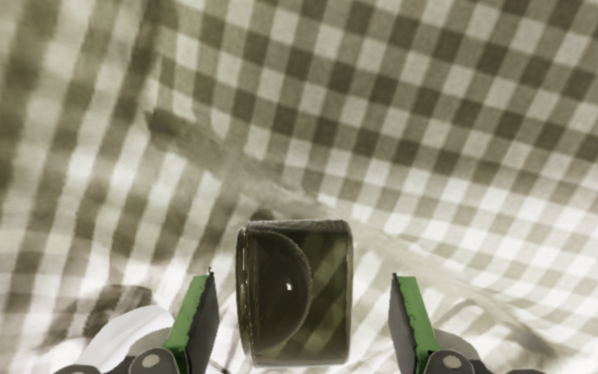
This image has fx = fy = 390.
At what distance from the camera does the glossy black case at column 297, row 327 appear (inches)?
6.5 in

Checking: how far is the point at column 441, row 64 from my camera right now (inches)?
5.8 in

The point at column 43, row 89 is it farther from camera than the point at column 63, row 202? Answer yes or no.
no

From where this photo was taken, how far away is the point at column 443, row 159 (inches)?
6.3 in

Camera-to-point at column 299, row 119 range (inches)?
6.3 in

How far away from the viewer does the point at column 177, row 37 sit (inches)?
6.1 in

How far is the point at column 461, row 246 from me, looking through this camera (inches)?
6.9 in

